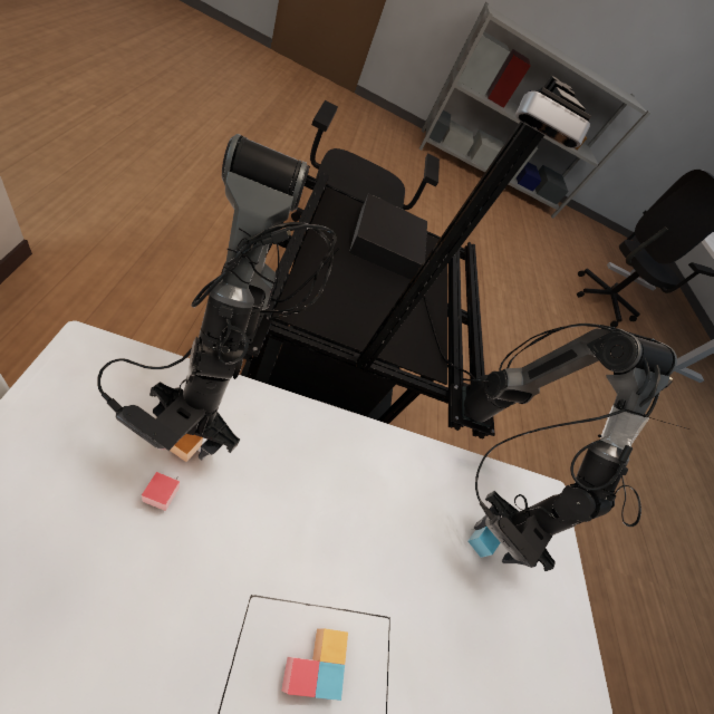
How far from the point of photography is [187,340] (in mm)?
1650

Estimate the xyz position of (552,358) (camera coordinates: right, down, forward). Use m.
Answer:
(0.383, 0.003, 0.742)

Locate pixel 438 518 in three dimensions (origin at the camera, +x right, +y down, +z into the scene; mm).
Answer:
(173, 341, 803)

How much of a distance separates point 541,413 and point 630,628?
3.442 ft

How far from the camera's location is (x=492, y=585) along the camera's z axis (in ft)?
2.51

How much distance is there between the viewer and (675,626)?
178.1cm

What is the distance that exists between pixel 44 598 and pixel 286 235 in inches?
23.16

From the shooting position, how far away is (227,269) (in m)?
0.48

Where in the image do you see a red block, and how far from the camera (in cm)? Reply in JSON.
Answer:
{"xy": [166, 485], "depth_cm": 61.0}

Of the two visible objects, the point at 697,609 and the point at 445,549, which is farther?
the point at 697,609

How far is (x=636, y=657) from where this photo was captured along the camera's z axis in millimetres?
1619

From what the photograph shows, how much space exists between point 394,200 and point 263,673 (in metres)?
1.99

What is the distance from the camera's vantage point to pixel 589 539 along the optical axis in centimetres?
187.4

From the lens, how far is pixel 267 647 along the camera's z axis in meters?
0.58

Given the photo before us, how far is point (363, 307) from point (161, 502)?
68.6 cm

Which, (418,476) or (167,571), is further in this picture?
(418,476)

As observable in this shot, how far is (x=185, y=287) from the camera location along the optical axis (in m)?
1.80
